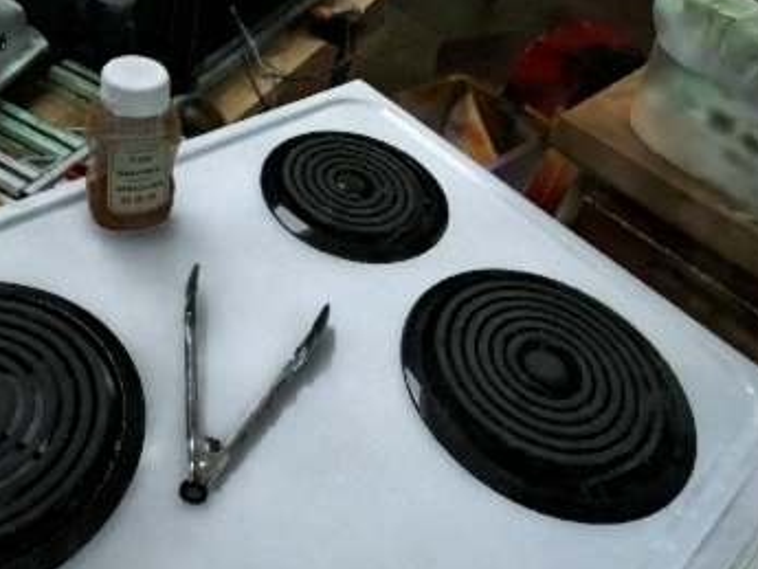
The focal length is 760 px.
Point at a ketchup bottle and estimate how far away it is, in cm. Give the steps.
Location: (119, 192)
Edge pixels: (90, 163), (173, 163)
Apparent span = 173 − 90 = 83 px
True span ≈ 6.7 cm
Distance from the camera = focal length × true span / apparent span = 760 × 6.7 / 83 = 61.3 cm
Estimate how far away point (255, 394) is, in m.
0.57
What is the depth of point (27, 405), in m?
0.51
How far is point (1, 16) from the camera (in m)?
0.94
